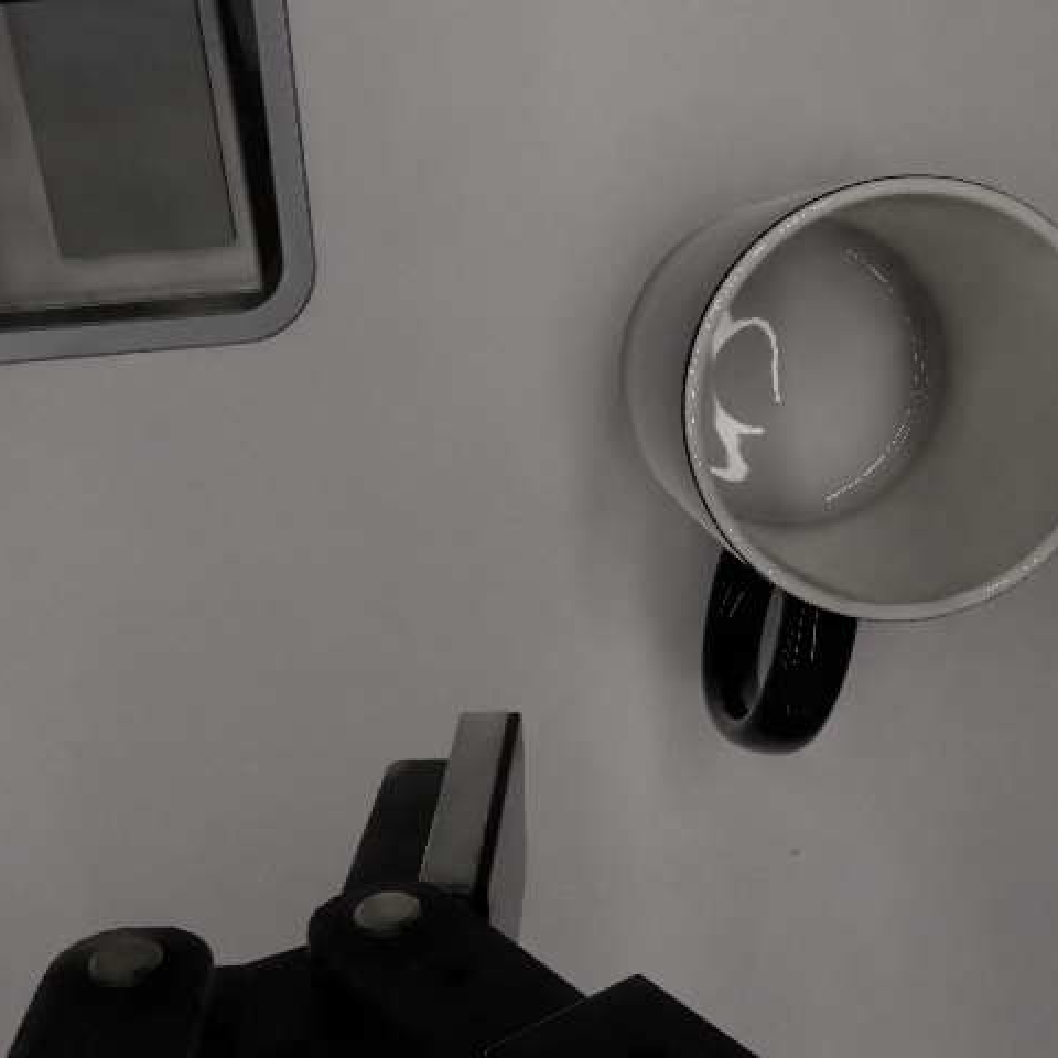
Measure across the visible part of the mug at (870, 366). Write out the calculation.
Actual size: about 8.2 cm
Edges: (820, 187), (940, 617)
Apparent size = sqrt((940 - 820)^2 + (617 - 187)^2) = 446 px
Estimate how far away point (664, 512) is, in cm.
35.5
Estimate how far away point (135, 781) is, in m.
0.352
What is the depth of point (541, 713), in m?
0.361
